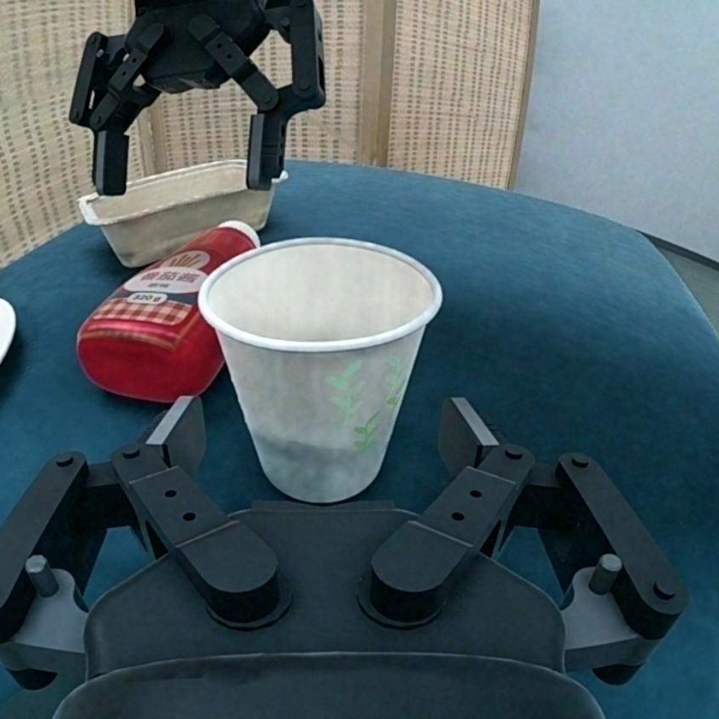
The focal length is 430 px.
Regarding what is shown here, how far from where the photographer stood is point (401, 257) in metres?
0.15

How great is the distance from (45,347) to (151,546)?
226mm

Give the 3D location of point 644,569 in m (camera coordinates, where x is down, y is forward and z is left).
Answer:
(0.040, 0.063, -0.056)

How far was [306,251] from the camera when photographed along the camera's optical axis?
158mm

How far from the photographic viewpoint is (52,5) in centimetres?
41.9

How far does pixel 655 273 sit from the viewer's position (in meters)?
0.40

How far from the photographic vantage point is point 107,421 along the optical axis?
7.31 inches

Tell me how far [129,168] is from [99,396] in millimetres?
795

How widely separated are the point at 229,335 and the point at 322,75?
0.524 ft

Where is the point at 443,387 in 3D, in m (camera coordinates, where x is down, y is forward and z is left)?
(0.014, 0.221, -0.044)

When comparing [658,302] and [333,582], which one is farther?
[658,302]

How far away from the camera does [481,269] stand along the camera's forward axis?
342 mm

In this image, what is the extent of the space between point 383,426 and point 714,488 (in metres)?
0.19

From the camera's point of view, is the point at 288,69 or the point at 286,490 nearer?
the point at 286,490

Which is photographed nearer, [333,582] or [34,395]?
[333,582]

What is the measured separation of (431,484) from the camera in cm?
17.1

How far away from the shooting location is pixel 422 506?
162mm
